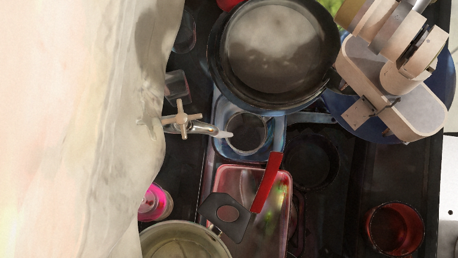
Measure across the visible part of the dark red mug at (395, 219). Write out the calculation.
Physical span ≈ 8.8 cm
Opposite edges: (384, 254), (401, 201)
Span in pixels = √((401 - 384)² + (254 - 201)²) = 56 px
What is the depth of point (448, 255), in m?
1.451
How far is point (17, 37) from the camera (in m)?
0.459
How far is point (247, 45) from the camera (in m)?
1.005
